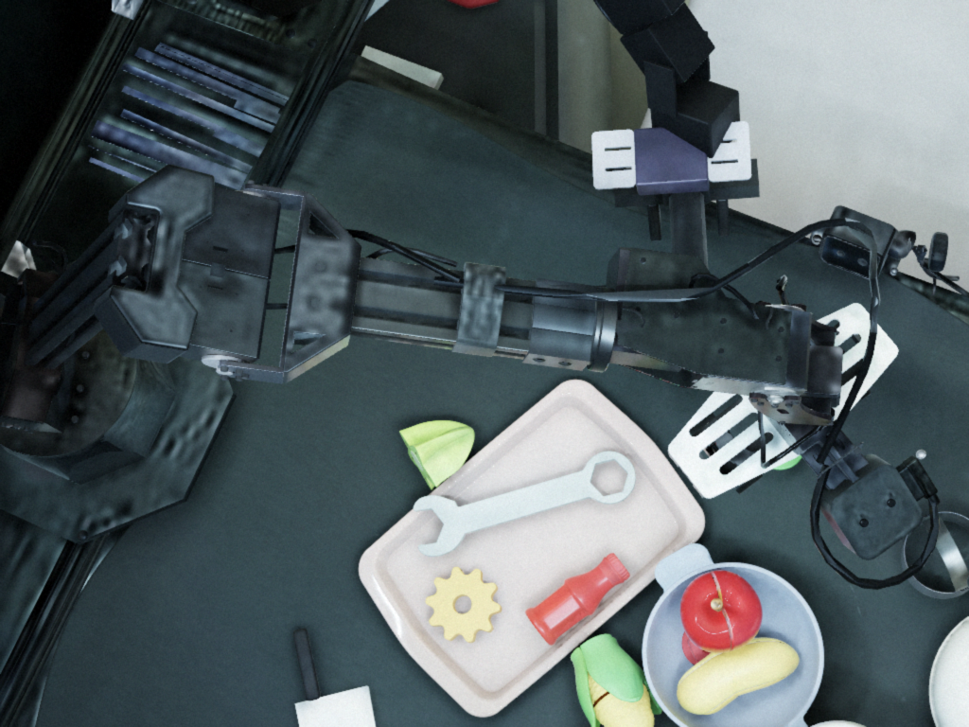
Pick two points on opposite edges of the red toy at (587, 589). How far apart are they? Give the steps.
Physical span ≈ 7.5 cm
Endpoints: (536, 629), (622, 563)
Apparent span = √((622 − 536)² + (629 − 563)²) = 108 px
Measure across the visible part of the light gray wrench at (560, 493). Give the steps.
Physical span ≈ 14.0 cm
Endpoints: (443, 523), (635, 475)
Apparent span = √((635 − 443)² + (523 − 475)²) = 198 px
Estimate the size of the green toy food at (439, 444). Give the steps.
Physical span ≈ 4.7 cm
Endpoints: (413, 462), (468, 426)
Apparent span = √((468 − 413)² + (462 − 426)²) = 66 px
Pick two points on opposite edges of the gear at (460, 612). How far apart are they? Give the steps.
Physical span ≈ 5.3 cm
Endpoints: (448, 639), (479, 570)
Apparent span = √((479 − 448)² + (639 − 570)²) = 76 px
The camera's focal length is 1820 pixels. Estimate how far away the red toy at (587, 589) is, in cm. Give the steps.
Distance = focal length × physical span / apparent span = 1820 × 7.5 / 108 = 126.4 cm
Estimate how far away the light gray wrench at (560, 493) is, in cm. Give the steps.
Distance = focal length × physical span / apparent span = 1820 × 14.0 / 198 = 128.7 cm
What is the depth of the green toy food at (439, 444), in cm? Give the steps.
Distance = focal length × physical span / apparent span = 1820 × 4.7 / 66 = 129.6 cm
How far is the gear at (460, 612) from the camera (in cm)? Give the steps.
Distance = focal length × physical span / apparent span = 1820 × 5.3 / 76 = 126.9 cm
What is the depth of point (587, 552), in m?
1.285
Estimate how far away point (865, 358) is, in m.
1.063
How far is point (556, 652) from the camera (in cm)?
126.2
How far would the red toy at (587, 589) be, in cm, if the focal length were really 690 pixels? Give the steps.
Distance = focal length × physical span / apparent span = 690 × 7.5 / 108 = 47.9 cm
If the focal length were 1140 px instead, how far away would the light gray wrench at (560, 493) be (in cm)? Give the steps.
Distance = focal length × physical span / apparent span = 1140 × 14.0 / 198 = 80.6 cm
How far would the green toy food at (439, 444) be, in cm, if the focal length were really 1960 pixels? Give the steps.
Distance = focal length × physical span / apparent span = 1960 × 4.7 / 66 = 139.6 cm
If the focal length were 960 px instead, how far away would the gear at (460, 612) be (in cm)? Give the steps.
Distance = focal length × physical span / apparent span = 960 × 5.3 / 76 = 66.9 cm
